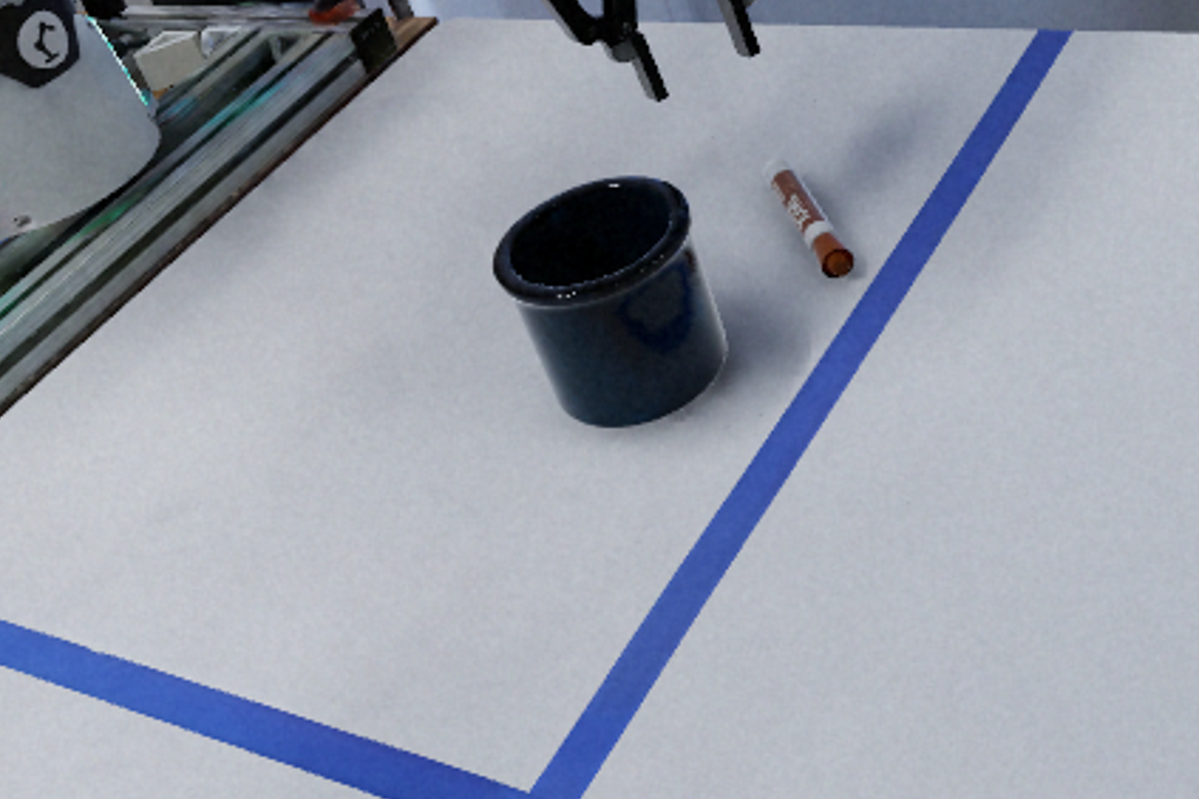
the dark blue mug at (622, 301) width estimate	3.7 inches
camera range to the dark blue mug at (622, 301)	33.6 inches
